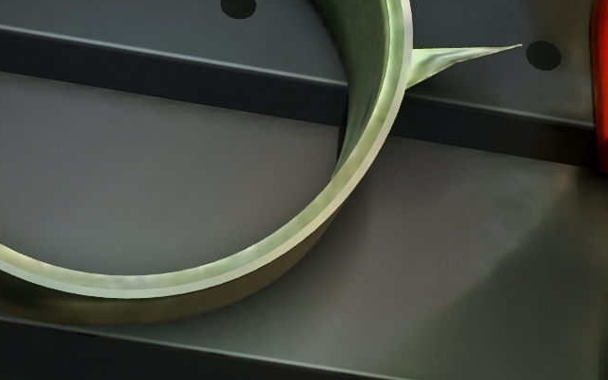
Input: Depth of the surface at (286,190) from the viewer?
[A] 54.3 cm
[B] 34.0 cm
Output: [B] 34.0 cm
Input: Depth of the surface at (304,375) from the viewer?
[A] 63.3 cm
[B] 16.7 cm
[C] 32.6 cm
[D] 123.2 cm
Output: [C] 32.6 cm
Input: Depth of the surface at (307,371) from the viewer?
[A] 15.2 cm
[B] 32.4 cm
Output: [B] 32.4 cm
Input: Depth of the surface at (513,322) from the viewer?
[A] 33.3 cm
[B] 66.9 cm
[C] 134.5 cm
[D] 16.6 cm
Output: [A] 33.3 cm
